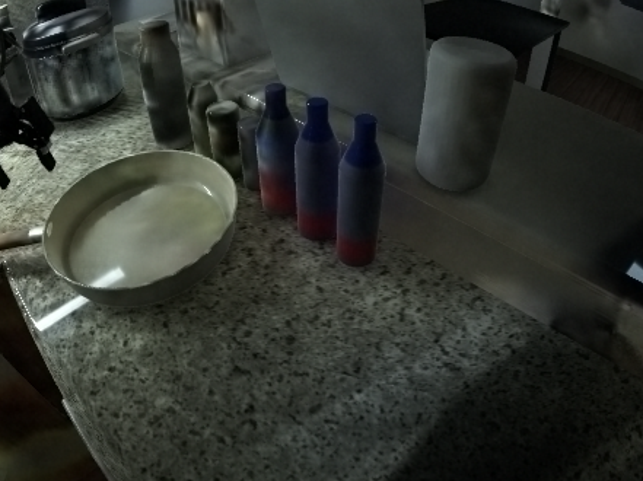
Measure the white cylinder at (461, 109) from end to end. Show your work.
Physical span ≈ 16.9 cm
Opposite edges: (443, 189), (478, 39)
Apparent span = sqrt((478 - 443)^2 + (189 - 39)^2) = 154 px
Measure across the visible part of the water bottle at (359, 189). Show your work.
Physical span ≈ 5.0 cm
Opposite edges: (338, 189), (383, 190)
Apparent span = sqrt((383 - 338)^2 + (190 - 189)^2) = 45 px
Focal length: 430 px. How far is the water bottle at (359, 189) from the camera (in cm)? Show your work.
Depth = focal length * physical span / apparent span = 430 * 5.0 / 45 = 47.8 cm
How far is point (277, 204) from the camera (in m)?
0.605
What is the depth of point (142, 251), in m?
0.548
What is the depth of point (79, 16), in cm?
76.2
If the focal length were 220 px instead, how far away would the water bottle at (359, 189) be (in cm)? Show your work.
Depth = focal length * physical span / apparent span = 220 * 5.0 / 45 = 24.4 cm
